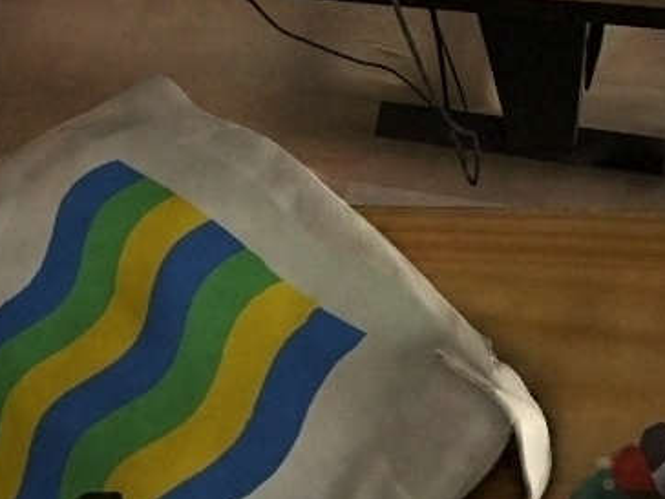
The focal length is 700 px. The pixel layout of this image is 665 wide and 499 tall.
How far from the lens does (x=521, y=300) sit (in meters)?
0.286

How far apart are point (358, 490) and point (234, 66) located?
1.254 meters

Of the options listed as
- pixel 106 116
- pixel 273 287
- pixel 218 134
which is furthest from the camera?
pixel 106 116

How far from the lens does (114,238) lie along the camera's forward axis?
34.1 cm

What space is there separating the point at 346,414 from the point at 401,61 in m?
1.116

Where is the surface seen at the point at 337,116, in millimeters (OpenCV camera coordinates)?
(10, -258, 1353)

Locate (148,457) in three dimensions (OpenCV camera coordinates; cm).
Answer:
(-8.0, 9.2, 32.2)

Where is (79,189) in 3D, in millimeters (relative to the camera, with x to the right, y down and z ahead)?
(-122, -30, 353)

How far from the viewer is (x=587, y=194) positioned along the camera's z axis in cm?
118.7

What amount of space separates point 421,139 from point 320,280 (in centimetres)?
94.8

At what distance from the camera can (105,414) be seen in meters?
0.335

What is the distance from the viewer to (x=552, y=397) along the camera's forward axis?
0.278m

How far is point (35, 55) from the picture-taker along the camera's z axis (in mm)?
1597

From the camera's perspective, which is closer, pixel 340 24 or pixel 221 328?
pixel 221 328

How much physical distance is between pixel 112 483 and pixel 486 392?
0.176 m

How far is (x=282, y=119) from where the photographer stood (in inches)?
54.70

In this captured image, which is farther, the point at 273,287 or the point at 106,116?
the point at 106,116

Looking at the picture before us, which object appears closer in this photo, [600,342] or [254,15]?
[600,342]

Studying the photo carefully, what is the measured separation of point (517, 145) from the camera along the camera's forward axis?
1.160 m

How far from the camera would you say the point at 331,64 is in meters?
1.369

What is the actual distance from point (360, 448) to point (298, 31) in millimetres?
1220

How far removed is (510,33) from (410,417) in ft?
1.712

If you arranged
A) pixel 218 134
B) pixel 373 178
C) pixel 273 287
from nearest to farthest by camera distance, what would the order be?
pixel 273 287 → pixel 218 134 → pixel 373 178
